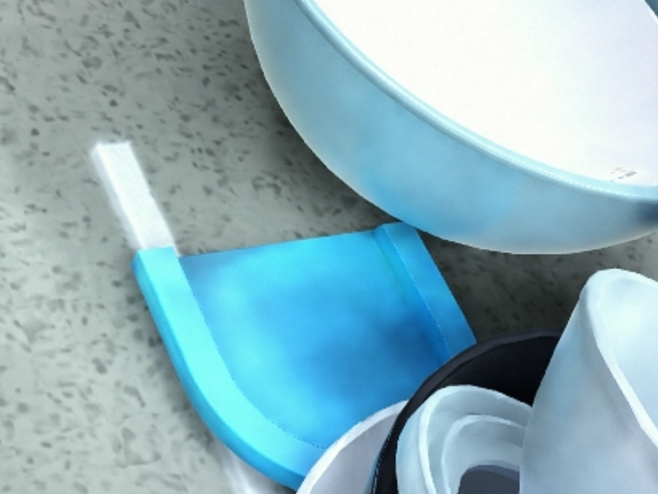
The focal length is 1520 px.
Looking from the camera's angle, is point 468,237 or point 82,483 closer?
point 82,483

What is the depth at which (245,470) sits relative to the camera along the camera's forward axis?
0.469 meters

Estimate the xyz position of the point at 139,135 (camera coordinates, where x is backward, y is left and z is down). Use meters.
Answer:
(-0.540, 0.068, -0.040)

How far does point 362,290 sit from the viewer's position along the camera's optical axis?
0.531m

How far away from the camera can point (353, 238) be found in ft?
1.789

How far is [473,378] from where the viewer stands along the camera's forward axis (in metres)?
0.440

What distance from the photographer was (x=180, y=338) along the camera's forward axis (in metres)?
0.479

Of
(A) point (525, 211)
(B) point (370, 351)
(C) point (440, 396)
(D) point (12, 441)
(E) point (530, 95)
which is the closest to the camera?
(C) point (440, 396)

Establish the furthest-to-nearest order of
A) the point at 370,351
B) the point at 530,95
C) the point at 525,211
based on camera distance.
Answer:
1. the point at 530,95
2. the point at 370,351
3. the point at 525,211

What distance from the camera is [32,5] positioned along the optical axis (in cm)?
56.0

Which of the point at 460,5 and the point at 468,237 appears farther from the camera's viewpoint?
the point at 460,5

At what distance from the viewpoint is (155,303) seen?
1.597 feet

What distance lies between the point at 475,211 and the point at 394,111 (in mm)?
47

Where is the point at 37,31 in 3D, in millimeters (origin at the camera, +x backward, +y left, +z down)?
(-552, 106, -79)

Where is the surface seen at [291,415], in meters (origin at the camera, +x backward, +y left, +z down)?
(-0.485, 0.012, 0.054)

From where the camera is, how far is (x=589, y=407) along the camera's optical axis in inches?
14.00

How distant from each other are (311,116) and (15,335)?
0.391 ft

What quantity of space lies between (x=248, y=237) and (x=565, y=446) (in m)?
0.194

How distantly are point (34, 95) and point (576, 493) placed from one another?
26.2 centimetres

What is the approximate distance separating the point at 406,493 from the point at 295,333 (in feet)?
0.494

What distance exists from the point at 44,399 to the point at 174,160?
11.7cm

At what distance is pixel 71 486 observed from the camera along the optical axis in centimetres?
44.1

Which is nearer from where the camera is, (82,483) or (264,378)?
(82,483)
